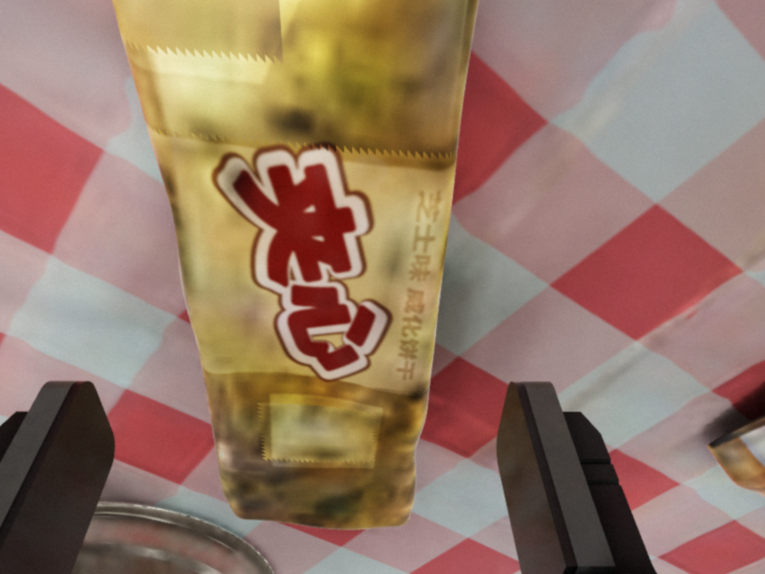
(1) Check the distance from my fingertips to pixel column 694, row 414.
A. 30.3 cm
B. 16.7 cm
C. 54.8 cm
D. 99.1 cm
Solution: B
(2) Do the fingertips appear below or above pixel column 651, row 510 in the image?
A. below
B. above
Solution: B
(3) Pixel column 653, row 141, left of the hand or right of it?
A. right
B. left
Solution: A
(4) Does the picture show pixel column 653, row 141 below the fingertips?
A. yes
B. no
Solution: B
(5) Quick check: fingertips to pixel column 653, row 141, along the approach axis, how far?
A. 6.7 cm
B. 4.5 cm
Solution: A
